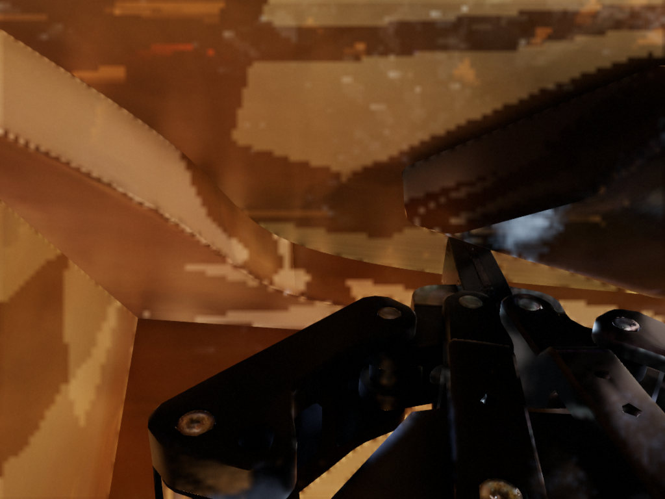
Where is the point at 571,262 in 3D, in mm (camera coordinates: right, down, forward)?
(60, 3, 146)

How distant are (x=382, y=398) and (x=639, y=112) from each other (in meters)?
0.073

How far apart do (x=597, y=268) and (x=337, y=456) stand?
0.274ft

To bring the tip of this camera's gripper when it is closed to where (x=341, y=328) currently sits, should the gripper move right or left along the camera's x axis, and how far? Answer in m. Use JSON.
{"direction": "left", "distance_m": 0.036}

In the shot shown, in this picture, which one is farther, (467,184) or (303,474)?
(467,184)

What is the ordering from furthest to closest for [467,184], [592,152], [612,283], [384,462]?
[612,283]
[467,184]
[592,152]
[384,462]

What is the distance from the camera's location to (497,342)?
0.363 feet

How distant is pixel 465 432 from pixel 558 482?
1.5 cm

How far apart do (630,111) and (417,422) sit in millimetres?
66

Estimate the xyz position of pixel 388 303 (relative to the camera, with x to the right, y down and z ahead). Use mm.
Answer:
(12, 11, 123)

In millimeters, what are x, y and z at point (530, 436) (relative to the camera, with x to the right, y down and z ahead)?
(28, 26, 82)

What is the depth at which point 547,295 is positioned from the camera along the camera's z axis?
14.0 cm

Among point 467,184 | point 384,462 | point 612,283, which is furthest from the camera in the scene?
point 612,283

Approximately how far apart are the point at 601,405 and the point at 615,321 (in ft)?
0.122

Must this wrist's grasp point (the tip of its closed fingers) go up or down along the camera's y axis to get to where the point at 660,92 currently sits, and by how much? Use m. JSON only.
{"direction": "up", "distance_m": 0.032}

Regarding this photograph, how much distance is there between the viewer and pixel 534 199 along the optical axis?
0.380 ft

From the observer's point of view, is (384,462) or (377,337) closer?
(384,462)

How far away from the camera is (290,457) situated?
3.28 inches

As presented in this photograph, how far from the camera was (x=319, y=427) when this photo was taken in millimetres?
109

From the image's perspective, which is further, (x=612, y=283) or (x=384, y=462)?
(x=612, y=283)

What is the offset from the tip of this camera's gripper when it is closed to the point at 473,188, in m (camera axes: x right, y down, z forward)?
(-0.007, -0.019, -0.044)

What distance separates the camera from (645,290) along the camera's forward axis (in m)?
0.170

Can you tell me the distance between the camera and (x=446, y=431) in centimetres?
9.1

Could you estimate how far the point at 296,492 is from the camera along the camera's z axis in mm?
88

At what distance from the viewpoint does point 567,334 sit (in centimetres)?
11.4

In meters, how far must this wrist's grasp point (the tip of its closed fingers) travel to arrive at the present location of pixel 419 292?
0.036
